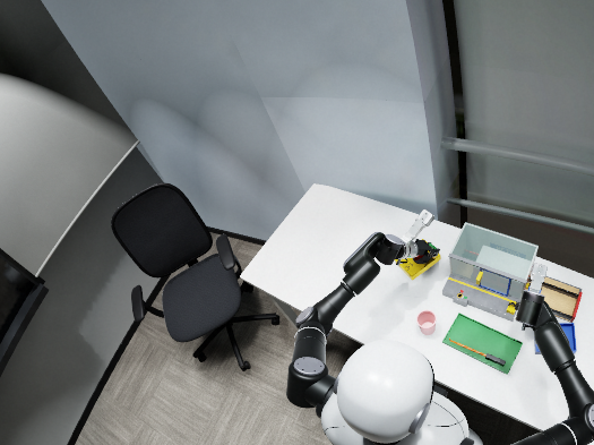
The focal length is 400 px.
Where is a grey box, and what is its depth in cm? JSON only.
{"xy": [481, 255], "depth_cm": 128.0}
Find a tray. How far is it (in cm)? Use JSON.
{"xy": [473, 334], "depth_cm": 130.4}
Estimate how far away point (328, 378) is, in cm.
87.0
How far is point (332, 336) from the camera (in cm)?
229.2
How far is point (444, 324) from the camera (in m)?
1.360
